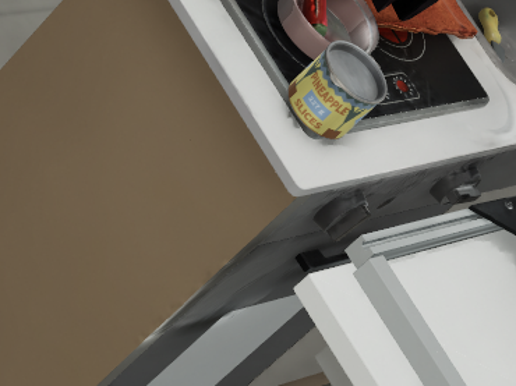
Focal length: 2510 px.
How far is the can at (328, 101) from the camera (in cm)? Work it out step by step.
True span: about 6.2 cm
Endpoints: (301, 72), (352, 126)
Span in the image = sqrt((352 - 301)^2 + (126 - 72)^2) = 74 px
Distance = focal length * true span / span in the image = 2510 * 6.2 / 74 = 210.3 cm
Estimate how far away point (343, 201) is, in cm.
214.0
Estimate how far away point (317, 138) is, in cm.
211.0
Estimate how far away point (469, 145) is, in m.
2.252
